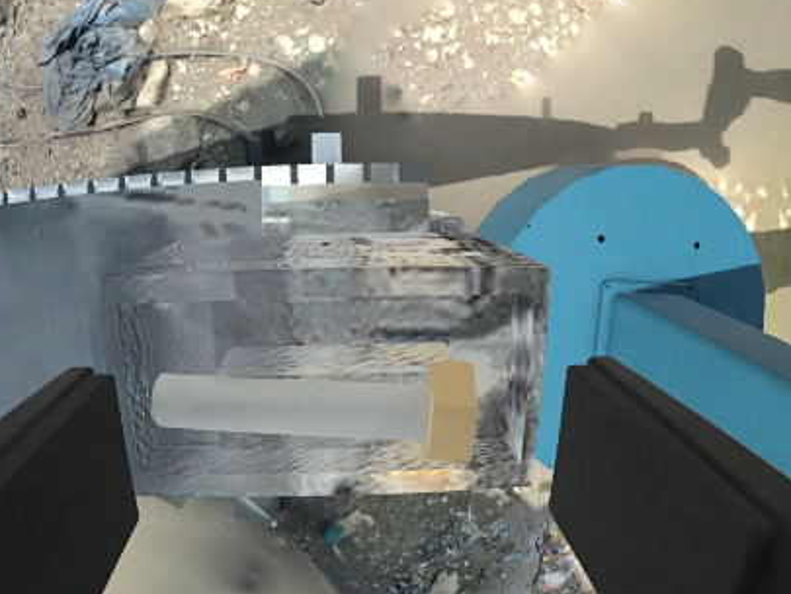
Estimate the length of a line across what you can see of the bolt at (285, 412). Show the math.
Real size ≈ 4.6 cm
Endpoints: (152, 412), (476, 412)
Apparent size = 476 - 152 = 324 px
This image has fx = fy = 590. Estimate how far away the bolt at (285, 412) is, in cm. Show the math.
Distance from the camera = focal length * real size / apparent size = 590 * 4.6 / 324 = 8.4 cm
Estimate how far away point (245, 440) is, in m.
0.089
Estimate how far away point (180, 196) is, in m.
0.141
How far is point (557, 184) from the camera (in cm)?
86.5
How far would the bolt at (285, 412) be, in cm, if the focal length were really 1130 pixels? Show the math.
Distance from the camera = focal length * real size / apparent size = 1130 * 4.6 / 324 = 16.0 cm
